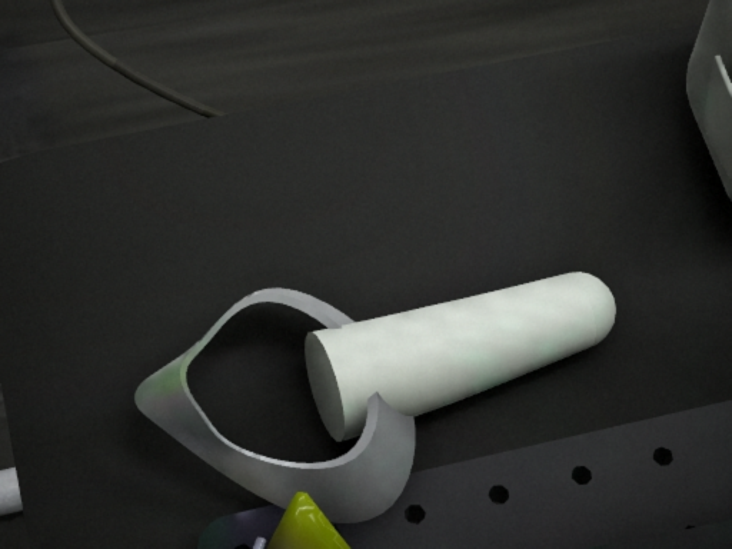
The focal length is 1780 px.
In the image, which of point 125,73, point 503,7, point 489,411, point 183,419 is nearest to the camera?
point 183,419

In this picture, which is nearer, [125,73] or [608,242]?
[608,242]

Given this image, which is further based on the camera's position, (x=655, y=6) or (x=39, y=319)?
(x=655, y=6)

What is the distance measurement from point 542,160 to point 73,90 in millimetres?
1004

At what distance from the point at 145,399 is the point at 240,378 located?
0.162 ft

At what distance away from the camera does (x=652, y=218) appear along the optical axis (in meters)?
0.582

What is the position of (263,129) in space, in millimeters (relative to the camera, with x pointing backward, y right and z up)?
(-592, -34, 48)

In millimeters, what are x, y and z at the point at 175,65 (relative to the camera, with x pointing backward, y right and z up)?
(-1555, -167, 183)

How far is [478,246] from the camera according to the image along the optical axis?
57.3 centimetres

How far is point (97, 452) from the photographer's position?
0.532m

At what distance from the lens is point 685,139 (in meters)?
0.597

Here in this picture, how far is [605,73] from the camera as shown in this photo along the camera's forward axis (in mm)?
609

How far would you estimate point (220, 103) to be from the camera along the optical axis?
5.045 ft

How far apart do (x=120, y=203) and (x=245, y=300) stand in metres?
0.076

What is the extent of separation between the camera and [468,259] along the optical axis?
57.1 cm

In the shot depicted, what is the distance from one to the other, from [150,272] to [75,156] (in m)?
0.051

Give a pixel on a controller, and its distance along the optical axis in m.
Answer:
(532, 320), 0.530 m

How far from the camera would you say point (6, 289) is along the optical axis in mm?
558
